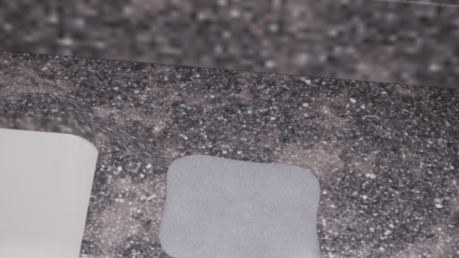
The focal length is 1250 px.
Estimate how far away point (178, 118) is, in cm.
117.9
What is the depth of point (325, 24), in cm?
119.6
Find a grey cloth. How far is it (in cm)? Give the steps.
Location: (222, 195)
Edges: (165, 204), (316, 220)
Apparent size = sqrt((316 - 165)^2 + (220 - 204)^2) = 152 px
Real size ≈ 13.2 cm
Distance = focal length * real size / apparent size = 1250 * 13.2 / 152 = 108.6 cm
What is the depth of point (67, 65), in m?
1.224
